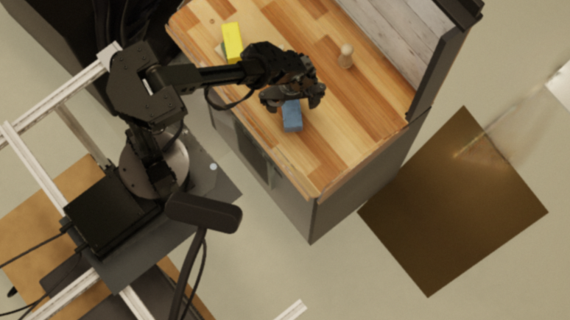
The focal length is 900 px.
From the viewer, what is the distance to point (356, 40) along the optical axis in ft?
4.920

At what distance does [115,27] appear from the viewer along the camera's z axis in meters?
1.607

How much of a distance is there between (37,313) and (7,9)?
2.893ft

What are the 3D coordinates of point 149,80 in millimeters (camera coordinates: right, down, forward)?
(-159, -94, 1053)

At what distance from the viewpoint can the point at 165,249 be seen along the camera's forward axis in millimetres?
1386

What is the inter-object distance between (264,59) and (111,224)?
0.361m

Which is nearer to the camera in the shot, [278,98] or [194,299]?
[278,98]

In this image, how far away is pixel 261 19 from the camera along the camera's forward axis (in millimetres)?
1509

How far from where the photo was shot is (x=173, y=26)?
4.943 feet

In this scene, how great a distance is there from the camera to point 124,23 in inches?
64.24

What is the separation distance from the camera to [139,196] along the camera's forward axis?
4.316 ft

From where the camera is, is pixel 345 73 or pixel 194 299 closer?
pixel 345 73

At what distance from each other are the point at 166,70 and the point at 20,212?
34.21 inches

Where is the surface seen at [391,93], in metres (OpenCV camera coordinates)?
(0.172, -0.109, 1.477)

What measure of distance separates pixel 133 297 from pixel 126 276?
3.6 cm

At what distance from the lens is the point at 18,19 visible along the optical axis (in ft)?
6.591

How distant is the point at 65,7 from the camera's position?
1.571 metres

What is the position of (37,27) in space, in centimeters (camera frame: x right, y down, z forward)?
(-50.3, -26.9, 179.7)

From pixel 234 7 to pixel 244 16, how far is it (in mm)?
24

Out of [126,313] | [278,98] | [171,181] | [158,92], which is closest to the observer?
[158,92]

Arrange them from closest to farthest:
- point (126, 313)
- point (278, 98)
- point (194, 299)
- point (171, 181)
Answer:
point (171, 181), point (278, 98), point (126, 313), point (194, 299)

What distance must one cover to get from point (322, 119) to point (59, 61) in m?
0.811
